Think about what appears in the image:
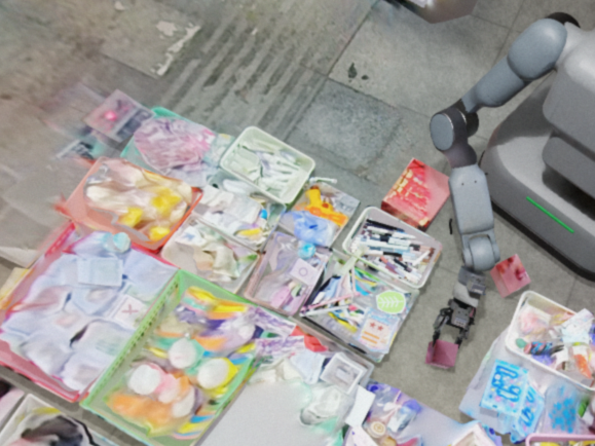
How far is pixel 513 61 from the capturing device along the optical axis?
1.50 meters

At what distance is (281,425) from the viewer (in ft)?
5.70

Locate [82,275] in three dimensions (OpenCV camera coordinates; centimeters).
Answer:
(-58.8, 14.5, 188.0)

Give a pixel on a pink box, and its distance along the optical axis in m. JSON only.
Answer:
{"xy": [444, 360], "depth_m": 1.827}

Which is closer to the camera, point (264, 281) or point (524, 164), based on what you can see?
point (524, 164)

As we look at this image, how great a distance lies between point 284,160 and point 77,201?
25.38 inches

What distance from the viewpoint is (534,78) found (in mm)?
1499

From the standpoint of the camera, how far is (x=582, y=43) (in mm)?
1400

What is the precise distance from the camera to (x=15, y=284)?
1.94m

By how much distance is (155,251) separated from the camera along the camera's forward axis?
1.97 metres

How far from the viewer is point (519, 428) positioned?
169.4cm

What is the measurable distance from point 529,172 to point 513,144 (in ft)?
0.33

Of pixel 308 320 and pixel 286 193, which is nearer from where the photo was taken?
pixel 308 320

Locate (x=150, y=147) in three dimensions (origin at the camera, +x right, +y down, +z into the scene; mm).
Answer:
(-460, -237, 2142)

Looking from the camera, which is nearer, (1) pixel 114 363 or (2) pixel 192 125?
(1) pixel 114 363

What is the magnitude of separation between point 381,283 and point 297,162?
1.609 ft

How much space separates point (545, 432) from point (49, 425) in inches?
50.71

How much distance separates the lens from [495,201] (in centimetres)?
201.3

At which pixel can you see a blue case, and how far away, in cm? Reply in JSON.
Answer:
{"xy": [497, 392], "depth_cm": 168.7}
